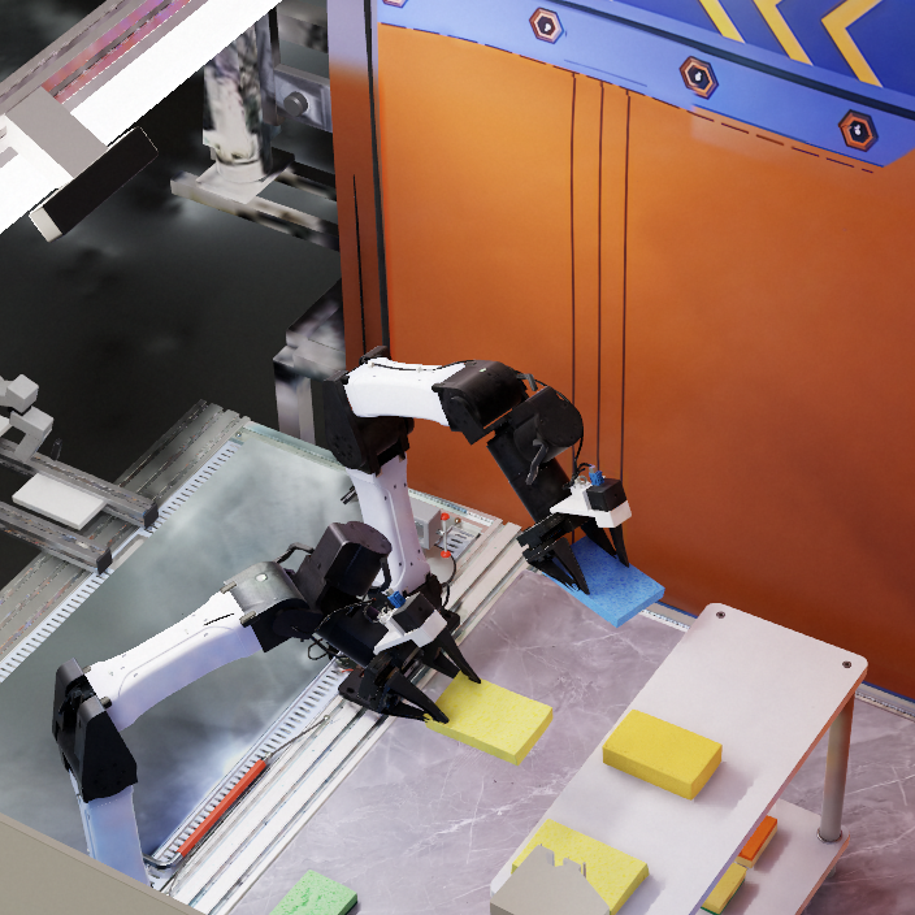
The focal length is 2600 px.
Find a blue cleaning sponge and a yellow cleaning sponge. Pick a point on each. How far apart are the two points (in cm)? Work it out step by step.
Blue cleaning sponge: pixel (603, 575), depth ≈ 294.5 cm
Yellow cleaning sponge: pixel (502, 737), depth ≈ 274.0 cm
Difference in the image plane ≈ 22.0 cm
Depth difference = 294.5 − 274.0 = 20.5 cm
Total distance = √(difference in the image plane² + depth difference²) = √(22.0² + 20.5²) = 30.1 cm
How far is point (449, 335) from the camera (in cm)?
343.6
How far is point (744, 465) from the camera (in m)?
3.271
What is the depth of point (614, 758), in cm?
278.3
